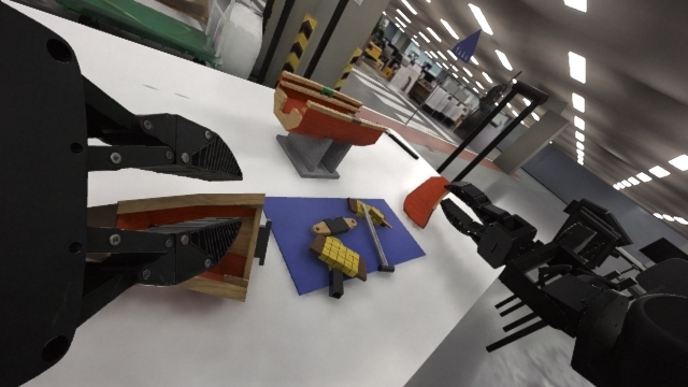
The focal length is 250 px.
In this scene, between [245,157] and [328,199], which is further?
[328,199]

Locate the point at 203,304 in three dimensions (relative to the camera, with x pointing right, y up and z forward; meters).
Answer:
(-0.108, -0.086, 0.193)

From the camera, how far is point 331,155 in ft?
1.405

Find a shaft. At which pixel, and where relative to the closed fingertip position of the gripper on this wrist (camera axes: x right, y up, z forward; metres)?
[383, 259], offset (0.141, -0.085, 0.151)

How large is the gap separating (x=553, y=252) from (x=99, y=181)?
0.570 meters

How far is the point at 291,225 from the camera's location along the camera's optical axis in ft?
0.987

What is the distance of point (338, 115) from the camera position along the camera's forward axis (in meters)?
0.337

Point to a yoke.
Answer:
[333, 227]

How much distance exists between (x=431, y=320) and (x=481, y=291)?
0.594ft

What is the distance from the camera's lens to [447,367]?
1.281 metres

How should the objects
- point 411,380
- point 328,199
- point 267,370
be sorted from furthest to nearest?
point 411,380, point 328,199, point 267,370

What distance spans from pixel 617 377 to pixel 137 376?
473 mm

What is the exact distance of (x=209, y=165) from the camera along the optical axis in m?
0.144

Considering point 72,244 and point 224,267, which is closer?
point 72,244

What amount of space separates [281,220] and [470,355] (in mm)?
1652

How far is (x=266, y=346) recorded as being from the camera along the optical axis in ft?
0.642

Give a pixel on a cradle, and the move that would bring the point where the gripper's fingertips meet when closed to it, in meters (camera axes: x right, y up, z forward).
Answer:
[306,161], offset (0.029, 0.055, 0.215)

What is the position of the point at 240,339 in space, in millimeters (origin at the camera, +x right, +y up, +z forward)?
(-78, -110, 190)

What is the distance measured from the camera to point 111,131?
0.100 meters

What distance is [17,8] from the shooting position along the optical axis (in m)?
0.316

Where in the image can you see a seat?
(352, 269)
